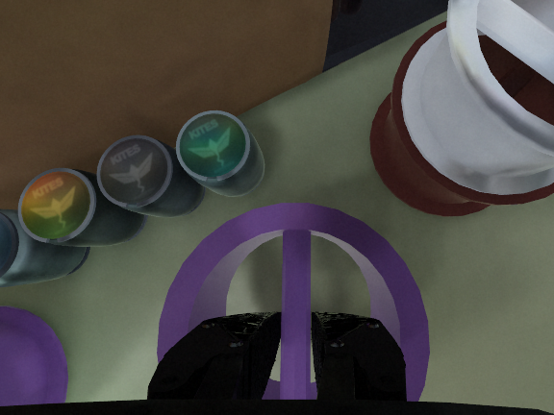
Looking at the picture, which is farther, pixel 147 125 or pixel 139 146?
pixel 147 125

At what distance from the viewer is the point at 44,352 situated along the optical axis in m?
0.257

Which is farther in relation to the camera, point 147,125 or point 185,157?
point 147,125

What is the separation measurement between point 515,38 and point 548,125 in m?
0.059

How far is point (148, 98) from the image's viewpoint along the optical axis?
20.9cm

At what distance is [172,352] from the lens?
0.084 metres

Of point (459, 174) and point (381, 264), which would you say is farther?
point (459, 174)

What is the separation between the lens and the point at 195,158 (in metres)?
0.202

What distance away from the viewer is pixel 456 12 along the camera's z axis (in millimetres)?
113

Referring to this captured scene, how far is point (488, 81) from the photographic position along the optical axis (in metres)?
0.108

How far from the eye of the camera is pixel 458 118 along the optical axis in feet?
0.448

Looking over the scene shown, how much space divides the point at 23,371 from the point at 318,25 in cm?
35.9

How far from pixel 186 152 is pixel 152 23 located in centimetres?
7.8

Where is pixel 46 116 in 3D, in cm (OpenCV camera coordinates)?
(-14.9, -6.0, 19.7)

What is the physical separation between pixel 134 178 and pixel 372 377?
0.201 m

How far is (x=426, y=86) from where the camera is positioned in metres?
0.159

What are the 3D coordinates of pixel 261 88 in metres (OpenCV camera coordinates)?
(-0.012, -0.110, 0.249)
